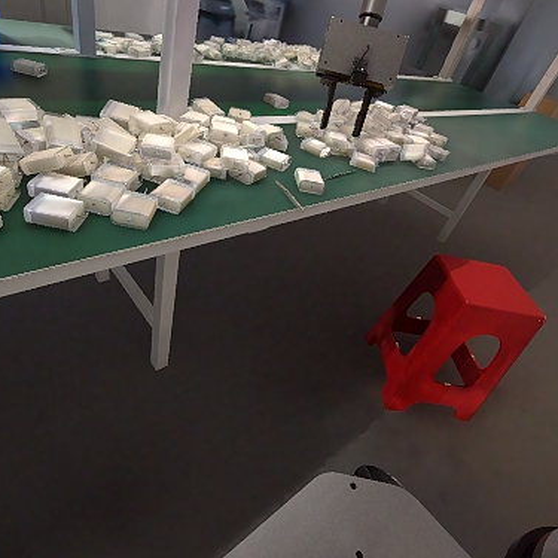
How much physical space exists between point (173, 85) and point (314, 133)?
29.7 cm

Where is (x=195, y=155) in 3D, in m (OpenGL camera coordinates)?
(-0.122, 0.179, -0.536)

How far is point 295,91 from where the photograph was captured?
1.11 meters

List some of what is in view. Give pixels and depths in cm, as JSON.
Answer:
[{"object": "white rectangular block", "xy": [231, 155], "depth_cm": 55.2}, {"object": "stand pole", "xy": [174, 58], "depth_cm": 59.9}]

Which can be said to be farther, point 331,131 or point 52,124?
point 331,131

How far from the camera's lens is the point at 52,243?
365 millimetres

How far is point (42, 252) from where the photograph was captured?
351 mm

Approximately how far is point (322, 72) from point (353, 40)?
0.227 feet

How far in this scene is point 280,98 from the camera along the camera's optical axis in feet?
3.07

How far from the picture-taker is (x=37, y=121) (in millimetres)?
486

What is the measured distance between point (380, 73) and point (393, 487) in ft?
2.52

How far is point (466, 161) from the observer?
37.74 inches

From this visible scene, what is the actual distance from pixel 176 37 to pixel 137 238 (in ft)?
1.24

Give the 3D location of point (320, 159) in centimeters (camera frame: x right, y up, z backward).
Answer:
(7.7, 22.8, -73.0)

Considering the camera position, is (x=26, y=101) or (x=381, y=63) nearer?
(x=26, y=101)

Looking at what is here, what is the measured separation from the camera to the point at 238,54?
129.4 cm

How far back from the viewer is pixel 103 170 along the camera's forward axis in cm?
46.3
